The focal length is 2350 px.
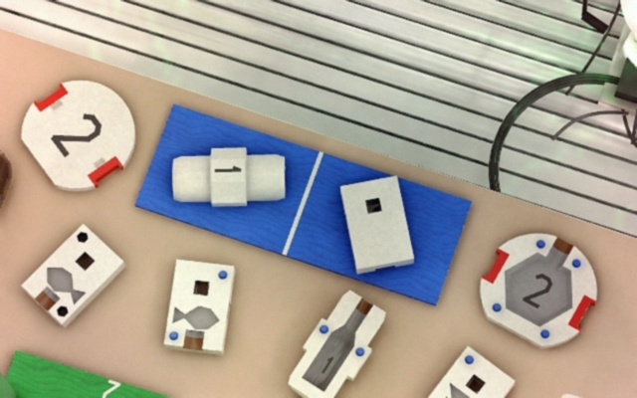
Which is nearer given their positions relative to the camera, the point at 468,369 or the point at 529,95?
the point at 468,369

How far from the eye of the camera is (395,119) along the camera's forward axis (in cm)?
289.0

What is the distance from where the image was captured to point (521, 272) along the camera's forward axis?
2.673m

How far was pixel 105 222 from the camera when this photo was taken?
2.710 m

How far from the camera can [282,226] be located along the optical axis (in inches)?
106.18

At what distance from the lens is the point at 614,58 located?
2.888m

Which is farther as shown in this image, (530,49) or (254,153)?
(530,49)

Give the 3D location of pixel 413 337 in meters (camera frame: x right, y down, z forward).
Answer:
(0.108, 0.157, 2.663)

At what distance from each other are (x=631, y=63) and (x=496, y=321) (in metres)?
0.410

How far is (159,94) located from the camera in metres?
2.753

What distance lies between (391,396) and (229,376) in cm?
18.5

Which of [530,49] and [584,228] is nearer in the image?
[584,228]

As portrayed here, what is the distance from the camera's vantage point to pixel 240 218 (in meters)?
2.701

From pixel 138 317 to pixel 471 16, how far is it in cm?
59.4

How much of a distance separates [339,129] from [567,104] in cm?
28.2

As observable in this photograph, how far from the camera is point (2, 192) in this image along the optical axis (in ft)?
8.842

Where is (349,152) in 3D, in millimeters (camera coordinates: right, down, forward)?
(36, -54, 2727)
